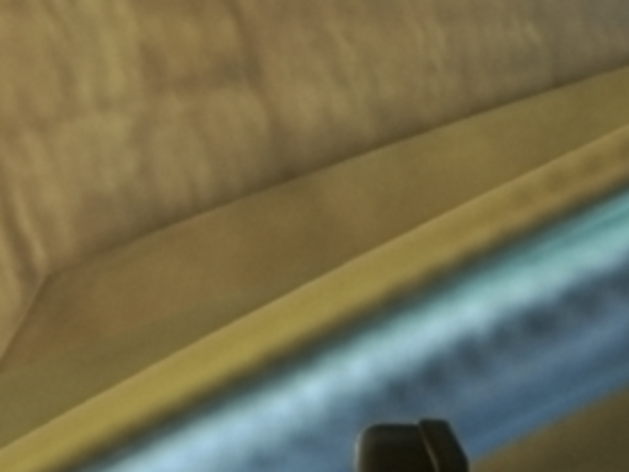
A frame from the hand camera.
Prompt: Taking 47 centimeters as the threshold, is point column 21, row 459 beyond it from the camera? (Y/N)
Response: N

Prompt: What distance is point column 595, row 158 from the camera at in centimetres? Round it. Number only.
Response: 20

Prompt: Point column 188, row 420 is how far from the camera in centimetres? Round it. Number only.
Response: 20

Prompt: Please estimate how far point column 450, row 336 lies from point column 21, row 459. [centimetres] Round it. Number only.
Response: 4

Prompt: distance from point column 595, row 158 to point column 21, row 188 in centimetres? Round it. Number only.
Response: 82

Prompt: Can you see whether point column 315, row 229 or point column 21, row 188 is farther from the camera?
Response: point column 21, row 188

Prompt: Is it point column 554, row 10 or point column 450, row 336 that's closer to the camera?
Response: point column 450, row 336

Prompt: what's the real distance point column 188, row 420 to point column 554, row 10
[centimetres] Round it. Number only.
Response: 79

